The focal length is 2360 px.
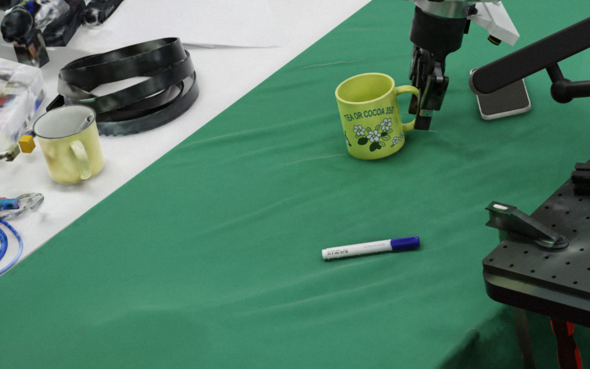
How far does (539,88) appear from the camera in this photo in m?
3.43

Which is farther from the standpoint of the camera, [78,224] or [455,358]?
[78,224]

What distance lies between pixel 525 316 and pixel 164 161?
749 mm

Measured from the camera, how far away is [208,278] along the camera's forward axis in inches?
124.52

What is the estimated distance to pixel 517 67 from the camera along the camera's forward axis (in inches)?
98.93

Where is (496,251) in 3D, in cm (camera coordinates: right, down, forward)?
(24.2, 8.0, 282.6)

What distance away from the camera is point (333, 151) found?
3.39m

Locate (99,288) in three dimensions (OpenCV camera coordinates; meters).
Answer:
(-0.265, 0.142, 3.196)

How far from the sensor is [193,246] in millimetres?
3246

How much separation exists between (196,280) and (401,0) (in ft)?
2.57

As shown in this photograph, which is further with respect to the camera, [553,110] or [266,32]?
[266,32]

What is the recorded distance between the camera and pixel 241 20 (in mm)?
3858

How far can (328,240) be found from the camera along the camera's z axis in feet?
10.47

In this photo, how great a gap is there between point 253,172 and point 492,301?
523 millimetres

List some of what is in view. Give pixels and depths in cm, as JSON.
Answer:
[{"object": "black coiled strap", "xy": [128, 127], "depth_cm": 359.4}, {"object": "pale yellow mug", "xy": [77, 154], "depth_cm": 344.3}, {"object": "yellow green mug", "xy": [379, 119], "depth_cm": 331.6}, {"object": "white marker", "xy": [338, 252], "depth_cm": 313.9}, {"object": "black coiled band", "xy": [147, 84], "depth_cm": 358.0}]

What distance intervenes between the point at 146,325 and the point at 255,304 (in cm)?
14.4

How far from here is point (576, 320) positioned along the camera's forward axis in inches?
107.38
